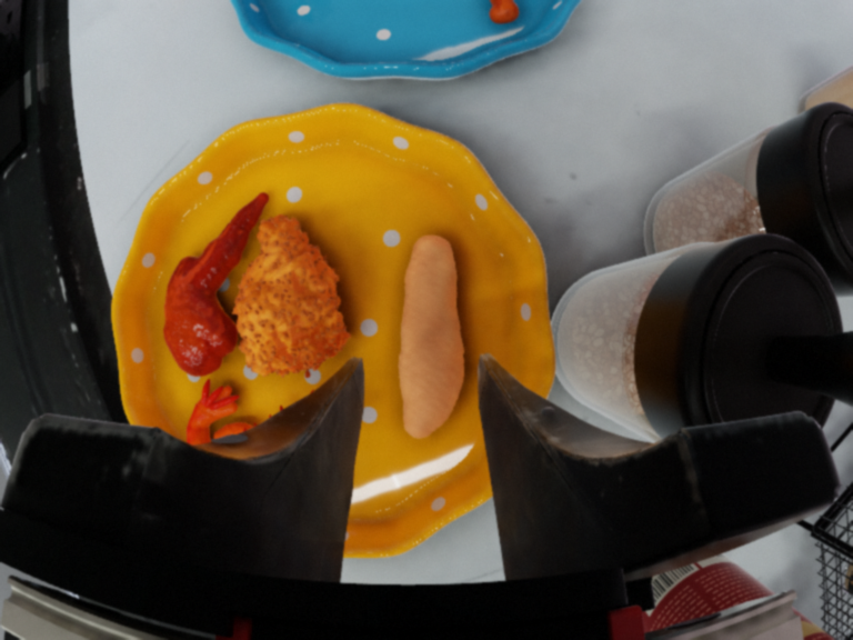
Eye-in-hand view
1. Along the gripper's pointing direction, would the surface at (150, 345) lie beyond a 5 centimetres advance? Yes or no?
no
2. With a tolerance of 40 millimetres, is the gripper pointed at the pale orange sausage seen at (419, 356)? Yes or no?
yes
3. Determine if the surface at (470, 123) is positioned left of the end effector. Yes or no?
no
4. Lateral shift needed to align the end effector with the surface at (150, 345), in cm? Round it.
left 13
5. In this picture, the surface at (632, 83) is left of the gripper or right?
right
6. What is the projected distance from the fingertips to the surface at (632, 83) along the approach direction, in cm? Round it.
13
